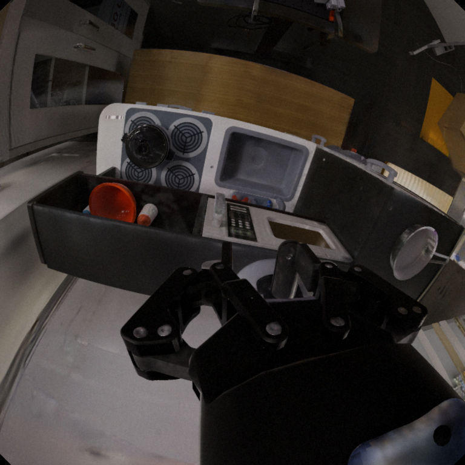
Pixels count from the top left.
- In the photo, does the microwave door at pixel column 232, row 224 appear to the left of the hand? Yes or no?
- yes
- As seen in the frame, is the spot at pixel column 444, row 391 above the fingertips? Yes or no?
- No.
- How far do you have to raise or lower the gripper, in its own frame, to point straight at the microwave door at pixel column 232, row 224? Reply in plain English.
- It's 1.5 inches down.
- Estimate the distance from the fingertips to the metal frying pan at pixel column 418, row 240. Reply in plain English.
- It's 14.7 inches.
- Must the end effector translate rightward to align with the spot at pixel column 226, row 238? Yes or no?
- no
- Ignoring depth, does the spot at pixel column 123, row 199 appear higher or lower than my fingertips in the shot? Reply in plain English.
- The spot at pixel column 123, row 199 is higher in the shot.
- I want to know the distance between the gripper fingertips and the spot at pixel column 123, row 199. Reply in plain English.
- About 15.1 inches from the spot at pixel column 123, row 199.
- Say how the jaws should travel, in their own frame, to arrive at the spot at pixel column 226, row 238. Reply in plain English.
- You'd move 1.1 inches left, 1.8 inches down and 5.9 inches forward.
